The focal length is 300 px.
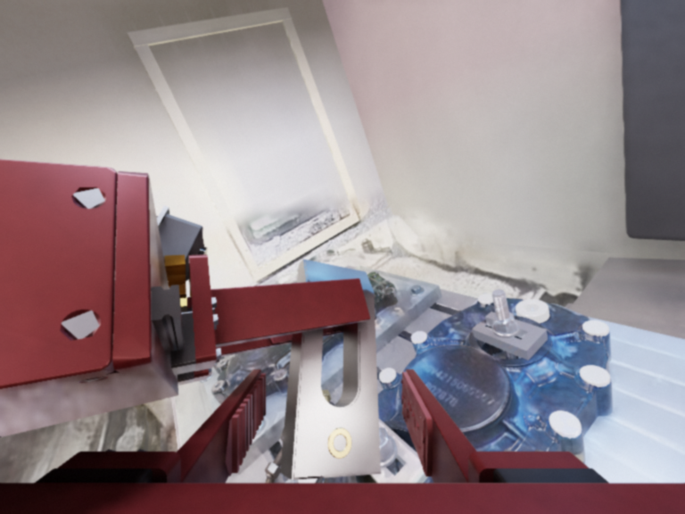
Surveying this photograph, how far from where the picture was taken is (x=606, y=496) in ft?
0.189

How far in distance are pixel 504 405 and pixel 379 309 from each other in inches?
13.57

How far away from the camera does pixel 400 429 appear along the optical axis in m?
0.327

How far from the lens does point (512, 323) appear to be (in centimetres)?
36.4

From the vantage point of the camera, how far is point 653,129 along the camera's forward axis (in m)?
0.626

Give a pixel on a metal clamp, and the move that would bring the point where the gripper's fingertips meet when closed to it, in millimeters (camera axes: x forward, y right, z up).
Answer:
[345, 423], offset (-16, 6, -6)

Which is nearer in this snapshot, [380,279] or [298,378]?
[298,378]

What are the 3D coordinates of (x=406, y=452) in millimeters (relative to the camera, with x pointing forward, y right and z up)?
(287, 61, -187)

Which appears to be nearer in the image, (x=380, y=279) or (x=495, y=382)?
(x=495, y=382)

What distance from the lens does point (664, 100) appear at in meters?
0.595

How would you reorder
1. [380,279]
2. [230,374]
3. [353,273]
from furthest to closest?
[380,279], [230,374], [353,273]

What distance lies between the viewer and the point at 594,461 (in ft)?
0.956

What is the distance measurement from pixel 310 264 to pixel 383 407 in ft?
0.971

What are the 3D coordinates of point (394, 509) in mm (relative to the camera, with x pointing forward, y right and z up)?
(55, 9, -46)

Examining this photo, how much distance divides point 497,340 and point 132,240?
404 millimetres

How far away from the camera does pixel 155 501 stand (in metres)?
0.056

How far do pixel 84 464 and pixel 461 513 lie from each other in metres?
0.084

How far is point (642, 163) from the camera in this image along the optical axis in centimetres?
66.5
